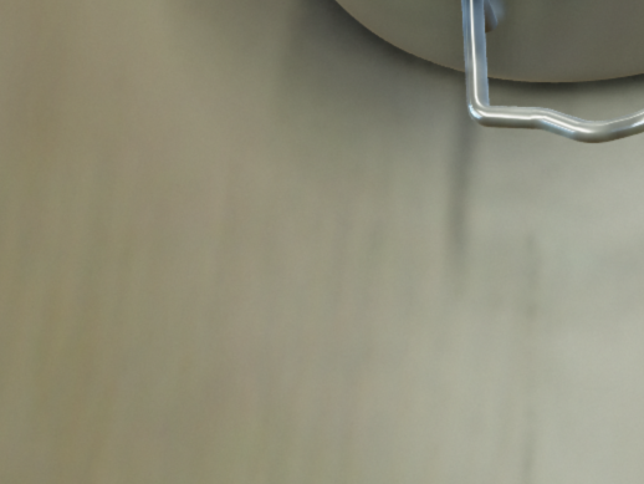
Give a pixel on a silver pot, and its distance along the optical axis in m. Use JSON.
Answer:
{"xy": [483, 14], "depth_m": 0.471}

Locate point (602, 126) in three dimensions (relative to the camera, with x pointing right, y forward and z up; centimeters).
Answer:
(3.1, 45.0, 1.3)

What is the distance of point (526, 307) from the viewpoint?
47.1 centimetres

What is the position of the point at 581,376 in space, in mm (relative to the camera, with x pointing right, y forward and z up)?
(29, 461, -15)

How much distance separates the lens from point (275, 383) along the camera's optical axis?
0.475m

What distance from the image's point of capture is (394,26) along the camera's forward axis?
495 mm

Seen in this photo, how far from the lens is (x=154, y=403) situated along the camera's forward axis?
0.478 metres

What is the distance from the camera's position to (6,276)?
500 millimetres

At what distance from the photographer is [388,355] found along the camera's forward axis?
472 mm

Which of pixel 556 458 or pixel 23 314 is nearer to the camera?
pixel 556 458

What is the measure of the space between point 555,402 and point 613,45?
4.7 cm

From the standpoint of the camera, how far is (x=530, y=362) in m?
0.465

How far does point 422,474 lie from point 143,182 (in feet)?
0.212

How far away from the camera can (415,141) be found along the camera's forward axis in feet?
1.619

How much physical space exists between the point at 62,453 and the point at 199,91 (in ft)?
0.186
